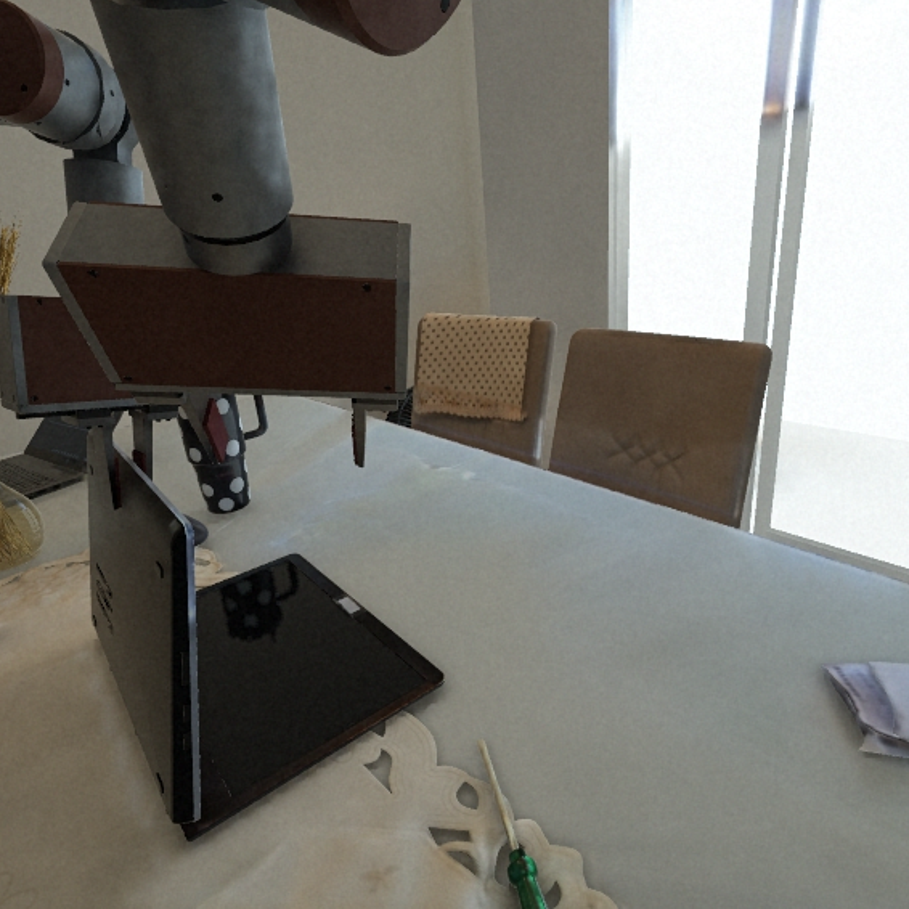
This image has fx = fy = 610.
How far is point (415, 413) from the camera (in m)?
1.613
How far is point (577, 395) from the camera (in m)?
1.261
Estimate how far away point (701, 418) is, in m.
1.072
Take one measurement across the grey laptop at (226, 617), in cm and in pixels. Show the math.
Actual span ≈ 31.9 cm
Opposite edges: (119, 446), (316, 762)
Apparent span = √((316 - 119)² + (762 - 446)²) = 372 px
